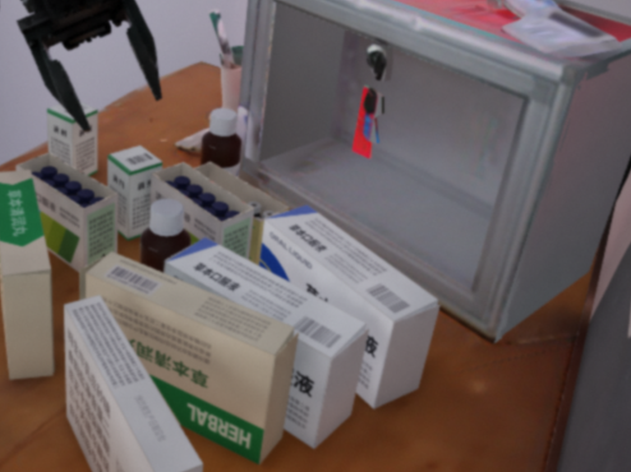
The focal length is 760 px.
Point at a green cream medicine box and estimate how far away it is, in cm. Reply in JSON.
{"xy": [30, 361], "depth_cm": 57.0}
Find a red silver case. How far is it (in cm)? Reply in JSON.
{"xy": [516, 56], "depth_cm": 56.2}
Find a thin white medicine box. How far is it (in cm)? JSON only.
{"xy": [143, 439], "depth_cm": 40.9}
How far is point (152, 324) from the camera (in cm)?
52.3
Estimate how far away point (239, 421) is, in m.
0.515
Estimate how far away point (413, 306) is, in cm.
55.0
